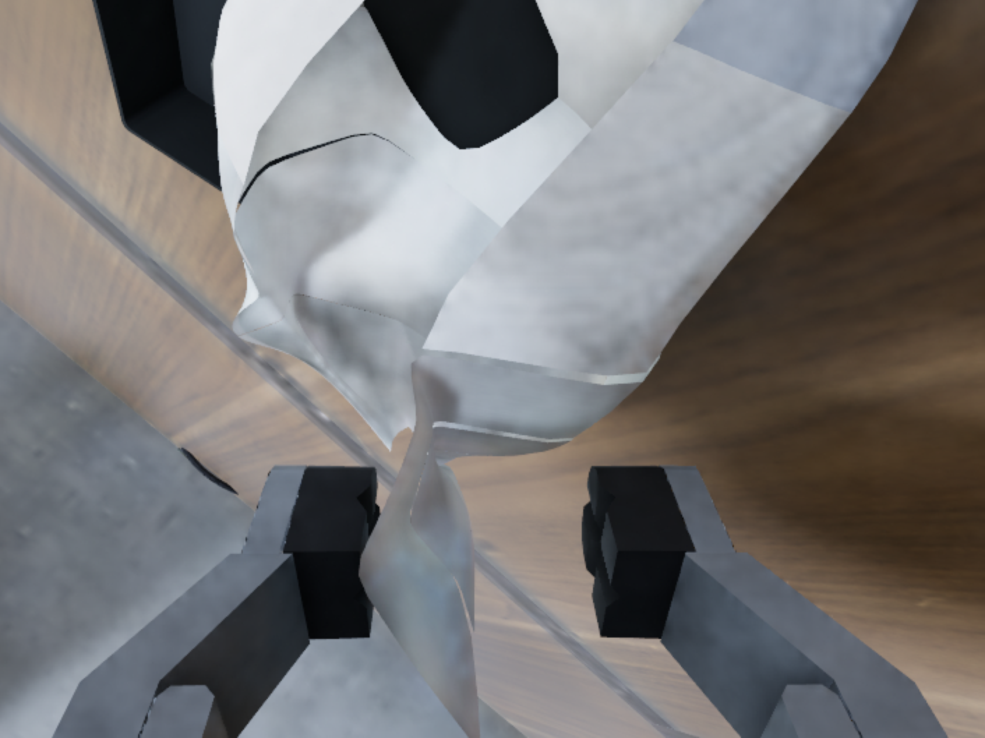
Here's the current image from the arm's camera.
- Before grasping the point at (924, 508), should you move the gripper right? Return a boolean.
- True
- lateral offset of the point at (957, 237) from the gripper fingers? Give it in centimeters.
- 6.8 cm to the right or so.
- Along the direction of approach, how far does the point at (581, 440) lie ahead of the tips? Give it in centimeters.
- Roughly 6.6 cm ahead of the tips.
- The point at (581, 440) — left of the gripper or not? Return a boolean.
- False
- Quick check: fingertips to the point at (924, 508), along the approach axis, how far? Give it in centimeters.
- Approximately 2.2 cm.
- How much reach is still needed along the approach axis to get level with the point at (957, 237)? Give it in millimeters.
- That'd be 15 mm.
